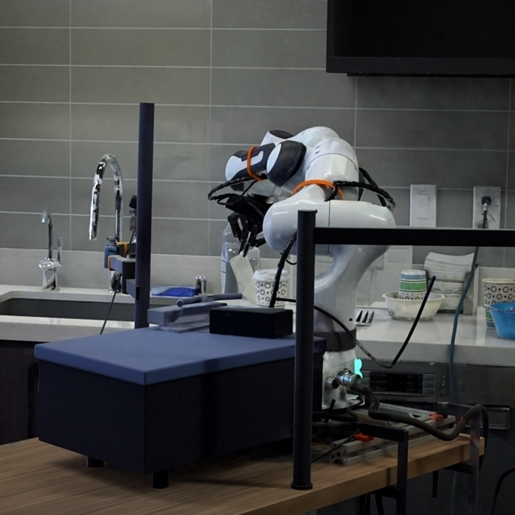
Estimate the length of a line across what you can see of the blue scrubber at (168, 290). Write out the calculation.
Physical size: about 11.8 cm
Edges: (151, 290), (195, 292)
Size in the image = sqrt((195 - 151)^2 + (292 - 290)^2) = 44 px
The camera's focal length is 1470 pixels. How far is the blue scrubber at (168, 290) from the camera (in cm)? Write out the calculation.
Distance = focal length * physical size / size in the image = 1470 * 11.8 / 44 = 394.2 cm
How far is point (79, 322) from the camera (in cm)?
352.3
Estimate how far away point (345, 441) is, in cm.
255.4
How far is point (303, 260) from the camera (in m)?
2.337
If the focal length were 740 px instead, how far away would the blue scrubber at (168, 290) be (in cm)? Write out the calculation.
Distance = focal length * physical size / size in the image = 740 * 11.8 / 44 = 198.5 cm
